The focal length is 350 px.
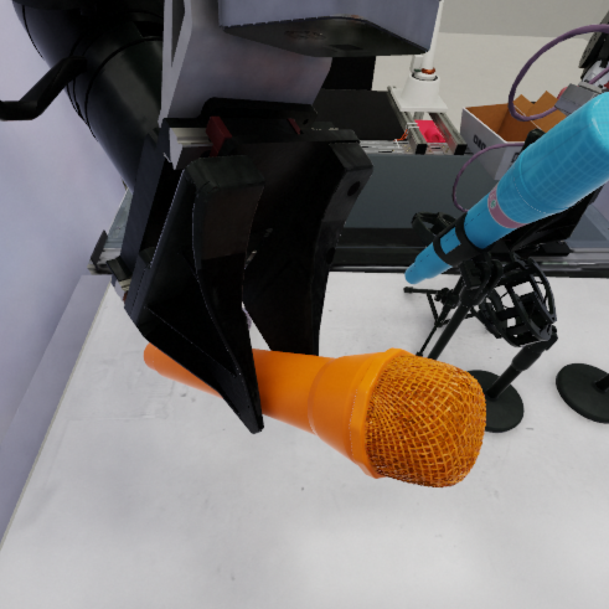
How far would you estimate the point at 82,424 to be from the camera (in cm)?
47.8

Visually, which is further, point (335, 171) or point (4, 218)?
point (4, 218)

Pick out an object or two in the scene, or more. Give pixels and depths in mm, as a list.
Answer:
- orange microphone (435, 409): 104 mm
- black tripod microphone stand (448, 304): 576 mm

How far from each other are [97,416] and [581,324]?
2.836ft

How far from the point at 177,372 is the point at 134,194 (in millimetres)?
122

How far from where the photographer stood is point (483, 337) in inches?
24.85

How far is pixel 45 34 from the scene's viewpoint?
0.15 meters

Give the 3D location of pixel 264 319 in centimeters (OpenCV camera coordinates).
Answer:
(-2.3, 1.2, 19.9)

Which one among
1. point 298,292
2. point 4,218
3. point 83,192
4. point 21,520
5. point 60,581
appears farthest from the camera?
point 83,192

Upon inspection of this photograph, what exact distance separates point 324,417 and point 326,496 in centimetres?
36.4

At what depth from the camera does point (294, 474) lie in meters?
0.44

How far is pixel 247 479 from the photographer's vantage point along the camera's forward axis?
43.3cm

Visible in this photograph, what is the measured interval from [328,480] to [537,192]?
0.39m

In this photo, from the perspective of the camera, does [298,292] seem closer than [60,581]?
Yes

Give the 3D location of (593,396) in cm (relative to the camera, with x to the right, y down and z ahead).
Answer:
(45.7, 15.3, 53.1)

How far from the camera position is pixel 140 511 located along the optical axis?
0.40m

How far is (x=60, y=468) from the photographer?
1.421 feet

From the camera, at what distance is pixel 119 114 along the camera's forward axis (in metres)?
0.14
